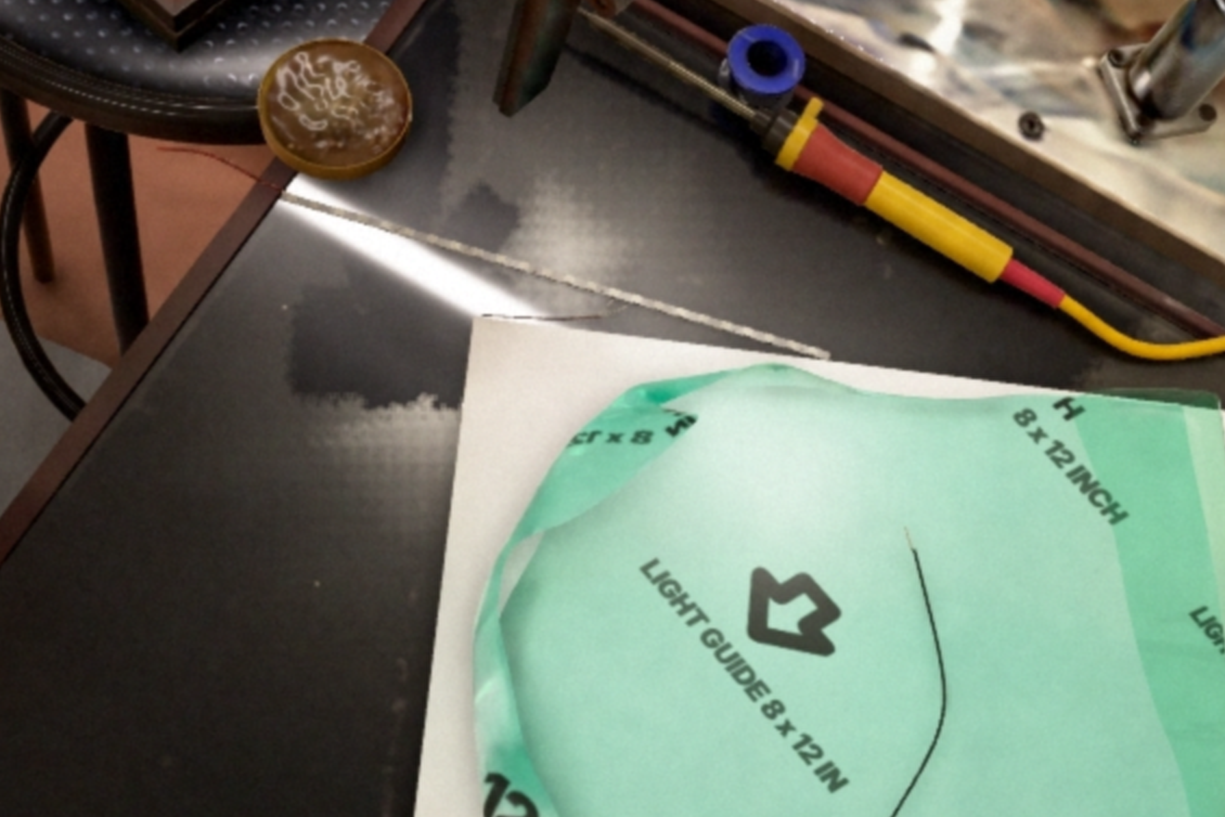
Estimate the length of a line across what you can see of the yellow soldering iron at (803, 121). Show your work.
Physical size ≈ 2.8 cm
Edge pixels: (776, 158), (819, 100)
Size in the image = sqrt((819 - 776)^2 + (158 - 100)^2) = 72 px
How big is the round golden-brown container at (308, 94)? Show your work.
Physical size ≈ 5.2 cm
Edge pixels: (258, 109), (411, 109)
Size in the image = 411 - 258 = 153 px
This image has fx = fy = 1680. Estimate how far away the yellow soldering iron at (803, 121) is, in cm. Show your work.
Depth = focal length * physical size / size in the image = 1680 * 2.8 / 72 = 65.3 cm
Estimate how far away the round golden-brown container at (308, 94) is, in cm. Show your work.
Depth = focal length * physical size / size in the image = 1680 * 5.2 / 153 = 57.1 cm
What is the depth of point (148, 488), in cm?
54.3
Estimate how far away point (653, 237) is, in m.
0.614
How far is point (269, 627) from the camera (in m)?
0.536
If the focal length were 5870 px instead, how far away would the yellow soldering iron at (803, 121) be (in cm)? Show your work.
Depth = focal length * physical size / size in the image = 5870 * 2.8 / 72 = 228.3 cm
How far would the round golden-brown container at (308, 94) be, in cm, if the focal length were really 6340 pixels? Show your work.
Depth = focal length * physical size / size in the image = 6340 * 5.2 / 153 = 215.5 cm
